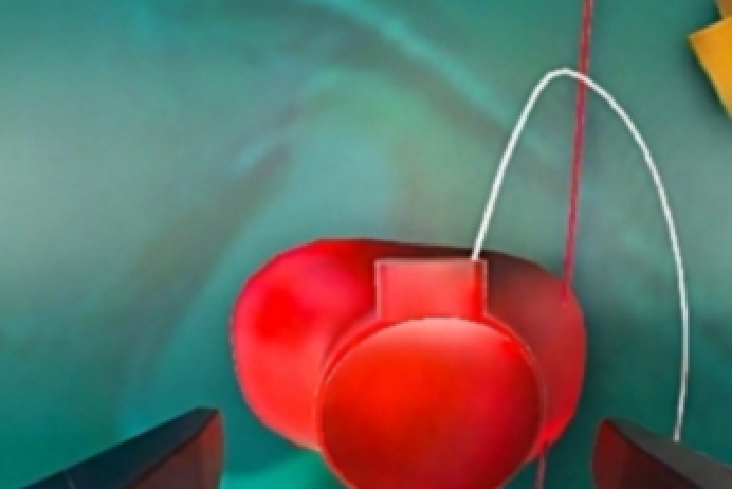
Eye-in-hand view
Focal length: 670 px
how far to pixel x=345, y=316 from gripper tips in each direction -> Left: 1.3 centimetres / up: 1.3 centimetres / forward: 3.0 centimetres
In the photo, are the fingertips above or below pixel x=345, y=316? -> Below
